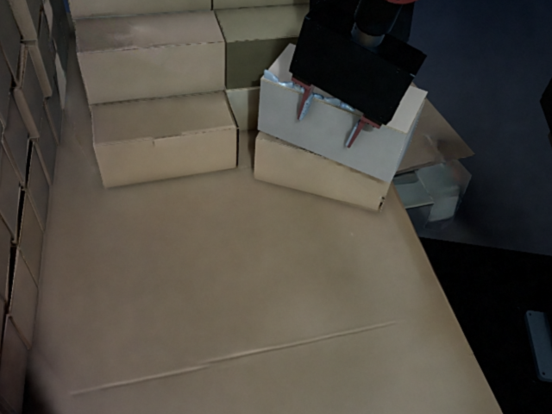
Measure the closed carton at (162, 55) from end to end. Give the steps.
True span: about 21.6 cm
Opposite edges: (78, 61), (225, 51)
Apparent span = sqrt((225 - 78)^2 + (61 - 51)^2) = 147 px
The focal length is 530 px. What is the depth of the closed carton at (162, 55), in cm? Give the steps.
Depth = focal length * true span / apparent span = 530 * 21.6 / 147 = 77.9 cm
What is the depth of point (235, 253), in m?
0.78
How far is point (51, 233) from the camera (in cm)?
77.2
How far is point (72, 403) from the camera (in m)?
0.61
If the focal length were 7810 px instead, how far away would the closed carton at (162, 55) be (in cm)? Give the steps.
Depth = focal length * true span / apparent span = 7810 * 21.6 / 147 = 1147.6 cm
